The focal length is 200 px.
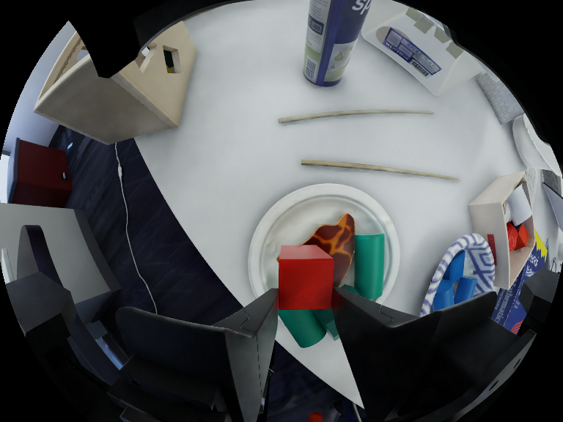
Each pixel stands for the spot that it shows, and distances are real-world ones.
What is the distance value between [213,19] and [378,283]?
450 millimetres

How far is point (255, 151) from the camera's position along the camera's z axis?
0.20 m

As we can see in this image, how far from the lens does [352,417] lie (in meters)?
0.15

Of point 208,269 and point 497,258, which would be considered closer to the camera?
point 497,258

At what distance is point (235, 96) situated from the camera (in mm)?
200

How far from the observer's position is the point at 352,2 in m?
0.08

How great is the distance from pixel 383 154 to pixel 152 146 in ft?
0.90

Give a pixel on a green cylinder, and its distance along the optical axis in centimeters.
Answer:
(363, 247), 16.1 centimeters

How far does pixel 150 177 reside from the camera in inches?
38.11

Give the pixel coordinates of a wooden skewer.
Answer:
(315, 163)

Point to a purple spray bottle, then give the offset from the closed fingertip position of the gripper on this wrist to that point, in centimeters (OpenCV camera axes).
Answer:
[325, 27], offset (2.5, -19.9, 1.0)

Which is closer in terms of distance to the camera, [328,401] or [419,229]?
[419,229]

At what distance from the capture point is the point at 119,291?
94.2 centimetres

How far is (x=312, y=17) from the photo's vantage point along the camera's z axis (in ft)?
0.35

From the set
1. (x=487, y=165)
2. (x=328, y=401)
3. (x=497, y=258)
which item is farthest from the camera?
(x=328, y=401)

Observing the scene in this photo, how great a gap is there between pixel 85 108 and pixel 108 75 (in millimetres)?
231

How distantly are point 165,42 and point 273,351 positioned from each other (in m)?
0.55

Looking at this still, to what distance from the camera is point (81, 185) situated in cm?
98.5

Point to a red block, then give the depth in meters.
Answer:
[311,283], 0.097 meters

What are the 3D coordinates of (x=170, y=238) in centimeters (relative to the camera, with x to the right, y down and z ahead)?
(-60.5, 15.0, 95.0)

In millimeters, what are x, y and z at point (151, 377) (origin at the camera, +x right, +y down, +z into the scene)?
(-28, 36, 25)
